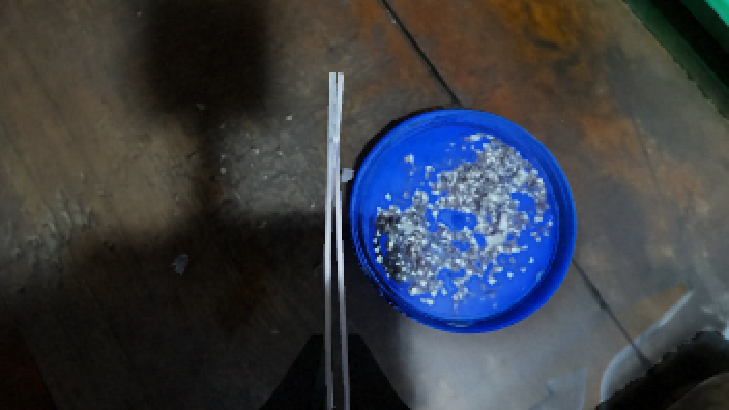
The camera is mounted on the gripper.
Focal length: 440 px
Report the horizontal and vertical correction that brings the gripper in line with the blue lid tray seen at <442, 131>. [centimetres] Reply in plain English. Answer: Needs 4.3 centimeters to the right and 3.6 centimeters up to point at the blue lid tray seen at <442, 131>.
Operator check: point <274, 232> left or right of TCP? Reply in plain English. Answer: Confirmed: left.
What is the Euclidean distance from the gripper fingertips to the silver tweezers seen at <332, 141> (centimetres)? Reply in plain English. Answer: 5.4 centimeters from the fingertips.
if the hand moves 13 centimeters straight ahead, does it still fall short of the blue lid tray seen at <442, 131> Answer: No
